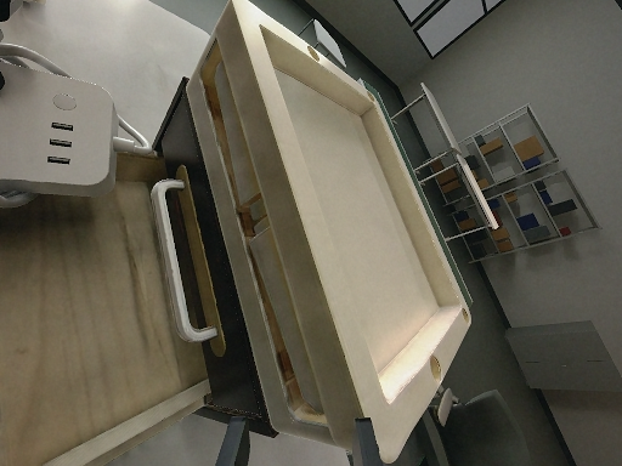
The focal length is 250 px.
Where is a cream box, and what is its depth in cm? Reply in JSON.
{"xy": [335, 244], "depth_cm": 21.2}
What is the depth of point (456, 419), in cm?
104.3
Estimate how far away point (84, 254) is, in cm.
30.5
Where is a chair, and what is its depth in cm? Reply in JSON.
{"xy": [481, 439], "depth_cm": 101.8}
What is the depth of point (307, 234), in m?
0.15
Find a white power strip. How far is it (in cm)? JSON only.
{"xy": [40, 119], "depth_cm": 17.7}
